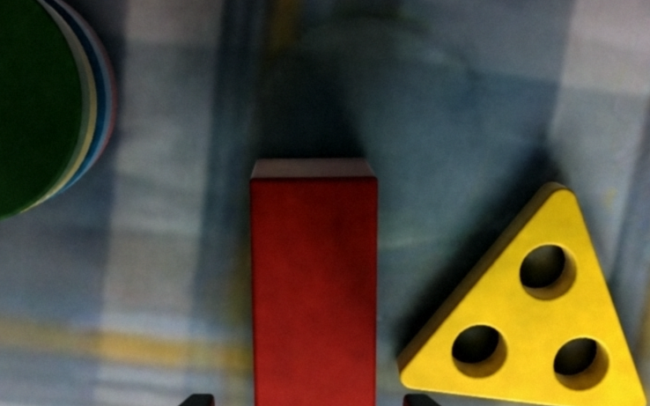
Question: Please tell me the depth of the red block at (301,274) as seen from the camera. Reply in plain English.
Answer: Maybe 151 millimetres.

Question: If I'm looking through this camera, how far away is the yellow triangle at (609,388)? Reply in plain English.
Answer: Roughly 177 millimetres from the viewpoint.

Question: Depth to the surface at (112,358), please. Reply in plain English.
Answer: 180 millimetres from the camera.

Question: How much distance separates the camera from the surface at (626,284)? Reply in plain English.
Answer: The surface at (626,284) sits about 181 millimetres away.

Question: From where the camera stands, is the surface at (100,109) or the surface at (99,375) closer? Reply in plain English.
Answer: The surface at (100,109), it seems.

